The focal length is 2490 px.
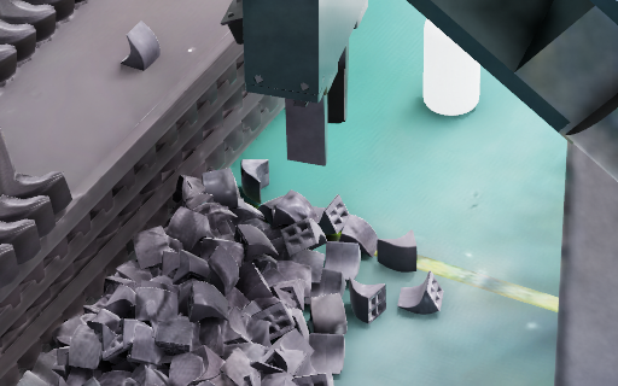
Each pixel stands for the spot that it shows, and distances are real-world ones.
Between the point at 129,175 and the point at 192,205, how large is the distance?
66mm

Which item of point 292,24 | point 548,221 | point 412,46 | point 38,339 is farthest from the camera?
point 412,46

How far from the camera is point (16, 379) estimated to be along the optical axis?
145.4 centimetres

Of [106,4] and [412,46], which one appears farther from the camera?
[412,46]

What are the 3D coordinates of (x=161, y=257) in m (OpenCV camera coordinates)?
(-0.090, 0.039, 1.523)

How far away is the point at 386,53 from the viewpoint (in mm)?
1755

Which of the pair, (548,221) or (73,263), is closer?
(73,263)

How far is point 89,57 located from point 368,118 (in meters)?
0.219

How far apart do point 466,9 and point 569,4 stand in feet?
0.081

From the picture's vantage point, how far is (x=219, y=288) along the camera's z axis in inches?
58.28

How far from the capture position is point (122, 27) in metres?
1.597

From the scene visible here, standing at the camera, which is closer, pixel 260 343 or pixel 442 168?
pixel 260 343

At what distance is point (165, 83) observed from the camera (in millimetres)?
1545

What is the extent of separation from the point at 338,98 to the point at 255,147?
0.539 feet

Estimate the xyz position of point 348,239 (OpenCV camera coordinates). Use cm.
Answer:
(2.5, 2.9, 156.5)

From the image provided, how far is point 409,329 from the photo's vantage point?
1513 millimetres

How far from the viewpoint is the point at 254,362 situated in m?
1.447

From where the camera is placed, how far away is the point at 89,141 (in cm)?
149.7

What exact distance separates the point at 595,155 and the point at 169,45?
1003mm

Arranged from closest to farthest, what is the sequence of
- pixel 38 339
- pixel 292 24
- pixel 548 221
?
1. pixel 292 24
2. pixel 38 339
3. pixel 548 221

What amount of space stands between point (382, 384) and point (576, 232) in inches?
16.87

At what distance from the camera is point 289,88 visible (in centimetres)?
140.0

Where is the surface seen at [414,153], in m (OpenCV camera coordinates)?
(0.070, -0.026, 1.659)
